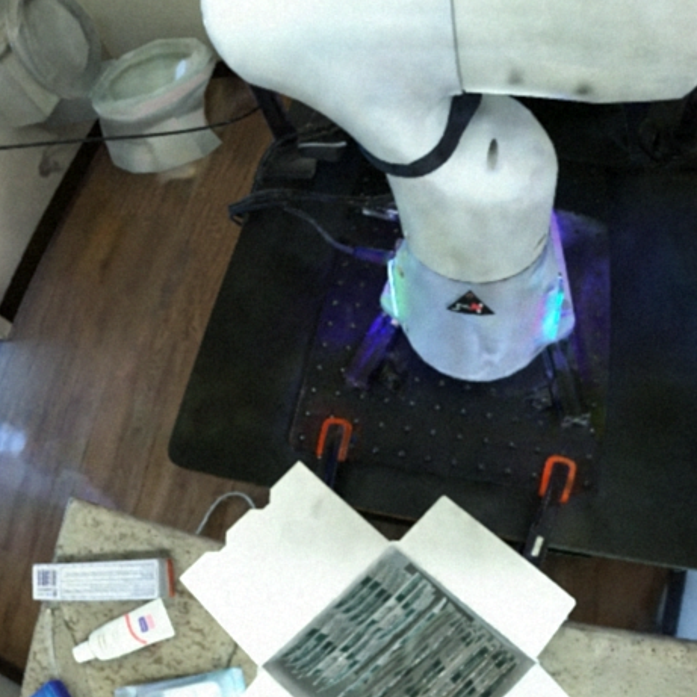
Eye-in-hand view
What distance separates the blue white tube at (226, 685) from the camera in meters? ~0.396 metres
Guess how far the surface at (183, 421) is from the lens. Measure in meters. ~0.597 metres
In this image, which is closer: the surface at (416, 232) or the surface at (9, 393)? the surface at (416, 232)
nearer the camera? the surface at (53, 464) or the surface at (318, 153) the surface at (318, 153)
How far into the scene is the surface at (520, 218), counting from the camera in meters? ~0.324 metres
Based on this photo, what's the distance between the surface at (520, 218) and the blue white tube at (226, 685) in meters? ~0.417 metres
